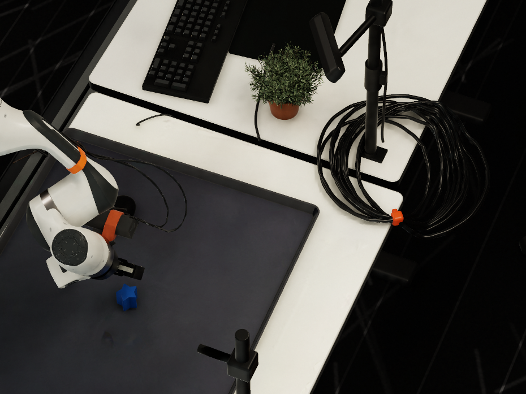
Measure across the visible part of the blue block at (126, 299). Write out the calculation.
True span ≈ 5.2 cm
Endpoints: (125, 284), (127, 309)
Span in pixels = √((127 − 125)² + (309 − 284)²) = 25 px
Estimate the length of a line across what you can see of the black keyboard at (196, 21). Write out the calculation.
True span ≈ 15.8 cm
Endpoints: (172, 12), (234, 35)
Span in pixels = √((234 − 172)² + (35 − 12)²) = 66 px
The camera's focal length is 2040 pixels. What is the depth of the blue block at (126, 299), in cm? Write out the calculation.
Depth = focal length × true span / span in pixels = 2040 × 5.2 / 25 = 424.3 cm
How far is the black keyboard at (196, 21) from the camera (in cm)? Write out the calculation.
Depth = focal length × true span / span in pixels = 2040 × 15.8 / 66 = 488.4 cm
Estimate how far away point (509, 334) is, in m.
5.08
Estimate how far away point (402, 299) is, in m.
5.14
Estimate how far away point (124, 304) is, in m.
4.18
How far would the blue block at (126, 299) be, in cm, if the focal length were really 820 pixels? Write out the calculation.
Depth = focal length × true span / span in pixels = 820 × 5.2 / 25 = 170.6 cm
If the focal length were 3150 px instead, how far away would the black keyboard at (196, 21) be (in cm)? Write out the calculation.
Depth = focal length × true span / span in pixels = 3150 × 15.8 / 66 = 754.1 cm
